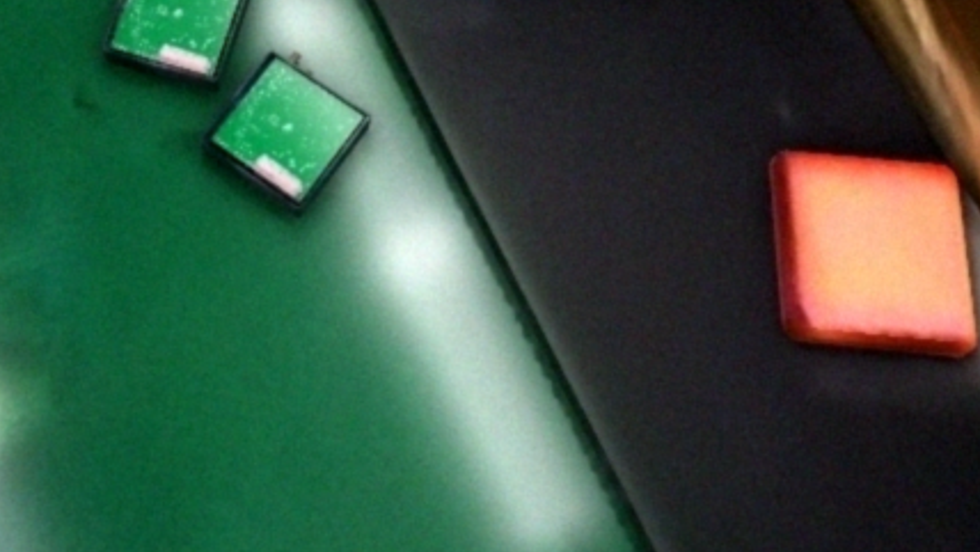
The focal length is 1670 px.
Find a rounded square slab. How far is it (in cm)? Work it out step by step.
Pixel: (898, 257)
Edge pixels: (872, 158), (872, 348)
Size in pixels = 348 − 158 = 190 px
Physical size ≈ 16.4 cm
Depth = focal length × physical size ÷ size in pixels = 1670 × 16.4 ÷ 190 = 144.1 cm
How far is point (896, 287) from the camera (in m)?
1.387
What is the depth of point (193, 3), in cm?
153.8
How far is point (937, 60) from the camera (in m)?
1.432
